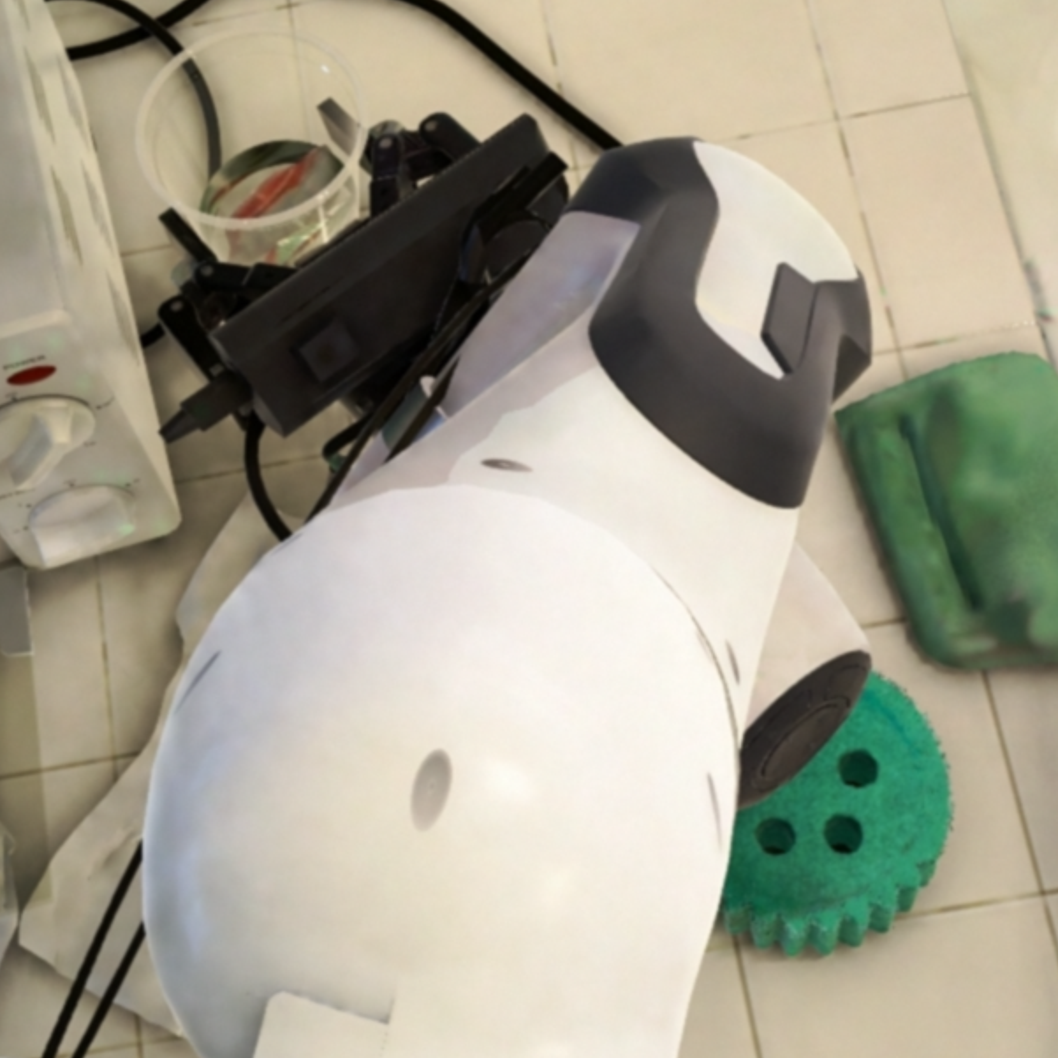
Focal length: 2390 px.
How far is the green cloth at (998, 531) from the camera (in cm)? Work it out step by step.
Actual size ~ 12.2 cm
Opposite edges: (936, 369), (1049, 661)
Size in the image = sqrt((1049 - 936)**2 + (661 - 369)**2) = 313 px
Depth = focal length * actual size / size in the image = 2390 * 12.2 / 313 = 93.2 cm
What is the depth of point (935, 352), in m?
0.95
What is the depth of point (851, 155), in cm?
99.8
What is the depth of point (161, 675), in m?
0.94
